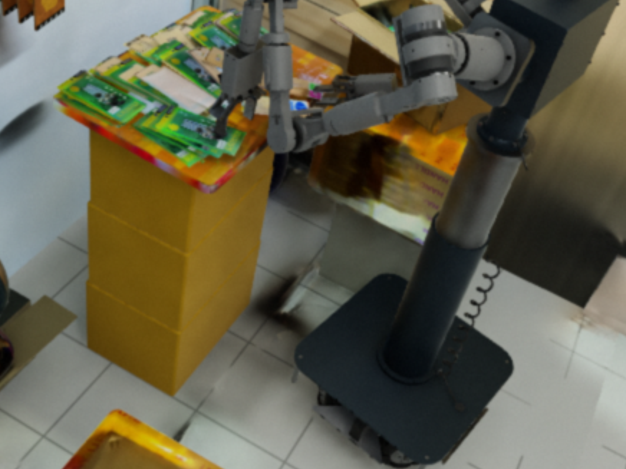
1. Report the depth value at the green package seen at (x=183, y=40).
around 211 cm
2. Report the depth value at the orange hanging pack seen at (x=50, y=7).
around 200 cm
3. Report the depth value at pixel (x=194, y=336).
around 249 cm
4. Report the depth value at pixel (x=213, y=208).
around 213 cm
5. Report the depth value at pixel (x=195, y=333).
around 249 cm
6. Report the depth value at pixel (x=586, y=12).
around 159 cm
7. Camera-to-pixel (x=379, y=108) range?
around 151 cm
